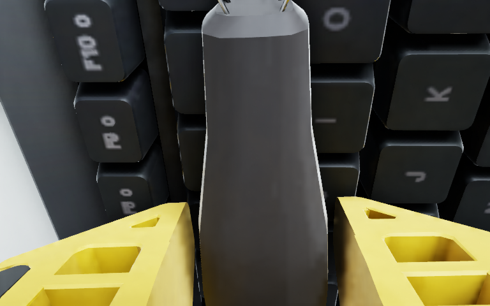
Is the gripper pointing at the surface at x=1, y=67 tightly enough, meaning within 2.9 cm? (yes/no) No
How far to the side of the end effector does the surface at x=97, y=220 lie? Left by 3.9 cm
Forward distance along the approach axis, fingertips to the surface at x=1, y=67? 0.6 cm
Determine how far the end effector tips are from the surface at x=31, y=172. 5.2 cm
